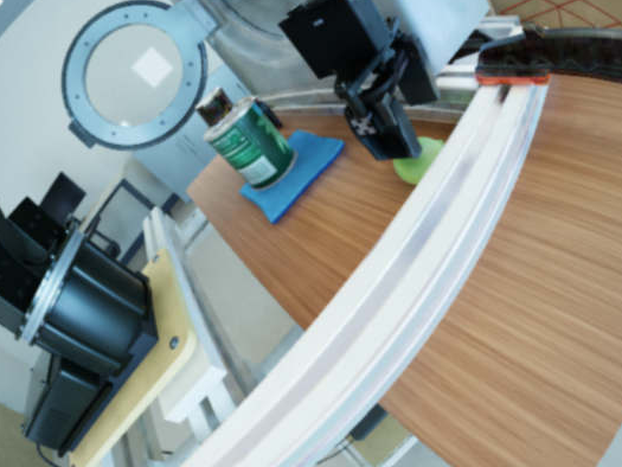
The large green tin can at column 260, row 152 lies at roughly 278 mm from the camera.
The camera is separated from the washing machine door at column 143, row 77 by 349 mm.
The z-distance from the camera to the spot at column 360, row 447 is 596 mm.
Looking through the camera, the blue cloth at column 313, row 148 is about 304 mm away.
